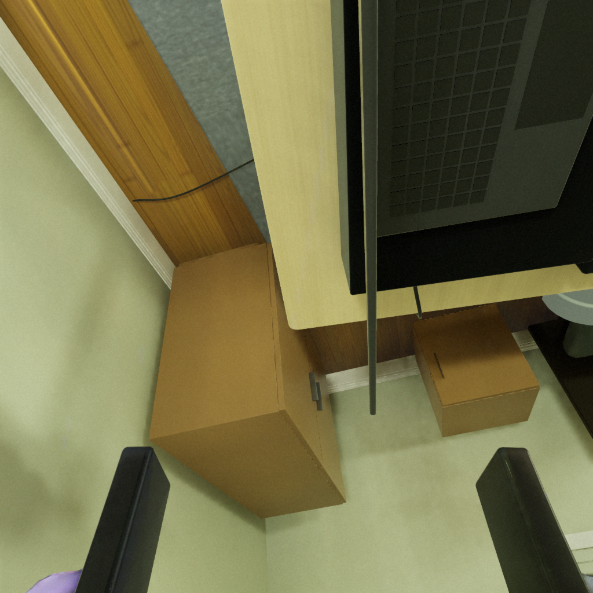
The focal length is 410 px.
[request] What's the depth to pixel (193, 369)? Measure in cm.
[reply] 142.6 centimetres or so.
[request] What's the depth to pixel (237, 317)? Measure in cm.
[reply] 152.6 centimetres or so.
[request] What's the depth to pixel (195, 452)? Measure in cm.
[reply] 140.7 centimetres or so.
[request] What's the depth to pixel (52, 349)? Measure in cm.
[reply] 103.1 centimetres or so.
